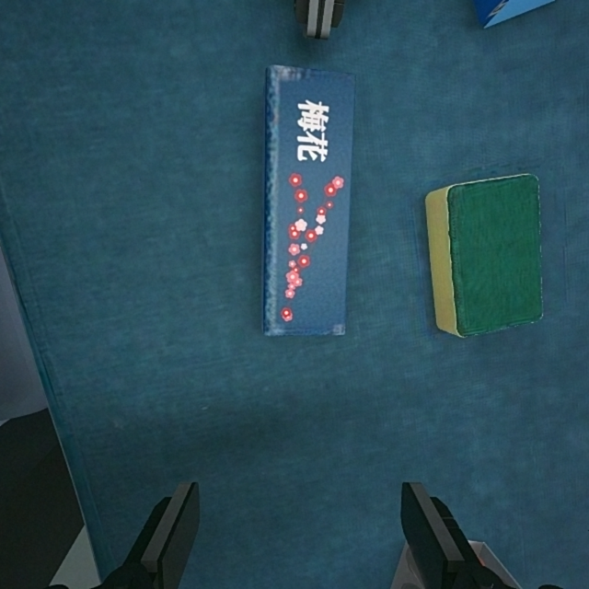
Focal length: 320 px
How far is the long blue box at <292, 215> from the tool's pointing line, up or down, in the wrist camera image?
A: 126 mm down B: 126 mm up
B
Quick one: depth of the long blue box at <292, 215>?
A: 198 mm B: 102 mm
A
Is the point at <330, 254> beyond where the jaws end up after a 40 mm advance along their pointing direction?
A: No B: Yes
B
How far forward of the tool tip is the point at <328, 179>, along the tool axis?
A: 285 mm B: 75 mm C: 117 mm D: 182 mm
B
